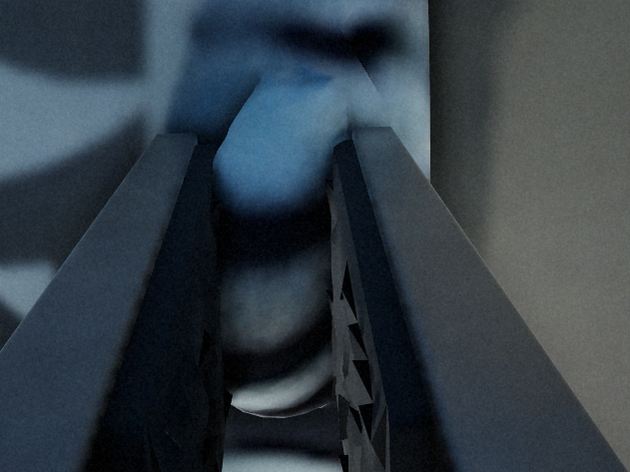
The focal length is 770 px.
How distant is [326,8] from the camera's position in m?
0.070

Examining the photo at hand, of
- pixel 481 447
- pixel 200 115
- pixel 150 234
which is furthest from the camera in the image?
pixel 200 115

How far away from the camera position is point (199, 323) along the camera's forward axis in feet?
0.169

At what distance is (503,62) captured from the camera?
88 millimetres

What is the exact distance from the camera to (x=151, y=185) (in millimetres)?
61

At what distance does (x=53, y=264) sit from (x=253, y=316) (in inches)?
1.07

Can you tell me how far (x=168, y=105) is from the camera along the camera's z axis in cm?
7.5

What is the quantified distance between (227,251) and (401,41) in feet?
0.091

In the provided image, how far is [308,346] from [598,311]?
0.042 m

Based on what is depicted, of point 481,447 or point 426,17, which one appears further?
point 426,17

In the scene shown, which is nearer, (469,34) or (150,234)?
(150,234)

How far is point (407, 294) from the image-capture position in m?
0.044

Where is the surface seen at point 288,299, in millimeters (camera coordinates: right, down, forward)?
(-2, 6, 68)

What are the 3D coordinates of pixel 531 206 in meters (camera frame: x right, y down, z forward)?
(0.026, -0.004, 0.093)

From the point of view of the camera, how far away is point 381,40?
7.3 cm

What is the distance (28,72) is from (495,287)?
0.056m

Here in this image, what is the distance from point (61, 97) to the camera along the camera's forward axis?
7.7cm

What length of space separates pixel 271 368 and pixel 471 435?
1.56 inches

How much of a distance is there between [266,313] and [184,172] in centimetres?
1.4

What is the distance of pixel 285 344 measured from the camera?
70mm

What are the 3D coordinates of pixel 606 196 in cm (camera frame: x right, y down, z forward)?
(3.4, -0.5, 9.0)

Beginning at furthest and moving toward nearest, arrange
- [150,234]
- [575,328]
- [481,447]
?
[575,328] → [150,234] → [481,447]
